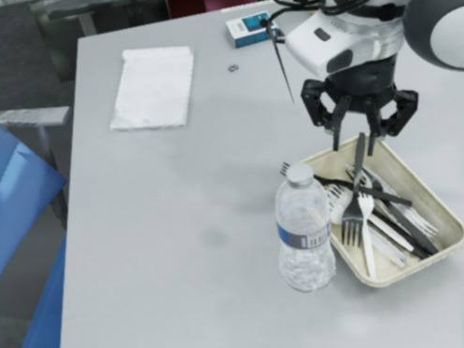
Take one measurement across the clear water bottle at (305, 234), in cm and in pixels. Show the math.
True size ≈ 5.9 cm
Edges: (279, 237), (330, 233)
Size in the image = √((330 - 279)² + (237 - 233)²) = 51 px
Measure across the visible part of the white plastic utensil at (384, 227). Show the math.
True size ≈ 7.3 cm
Edges: (369, 215), (412, 249)
Size in the image = √((412 - 369)² + (249 - 215)²) = 55 px
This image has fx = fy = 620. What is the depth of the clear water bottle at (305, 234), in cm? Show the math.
Distance from the camera = focal length × true size / size in the image = 620 × 5.9 / 51 = 71.7 cm
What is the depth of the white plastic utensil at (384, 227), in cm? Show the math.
Distance from the camera = focal length × true size / size in the image = 620 × 7.3 / 55 = 82.3 cm
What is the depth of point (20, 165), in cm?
121.8
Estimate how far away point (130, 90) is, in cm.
112.8
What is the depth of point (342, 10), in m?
0.63
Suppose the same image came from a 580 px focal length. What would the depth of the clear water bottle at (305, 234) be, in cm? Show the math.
Distance from the camera = focal length × true size / size in the image = 580 × 5.9 / 51 = 67.1 cm
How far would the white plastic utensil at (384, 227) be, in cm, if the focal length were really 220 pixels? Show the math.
Distance from the camera = focal length × true size / size in the image = 220 × 7.3 / 55 = 29.2 cm
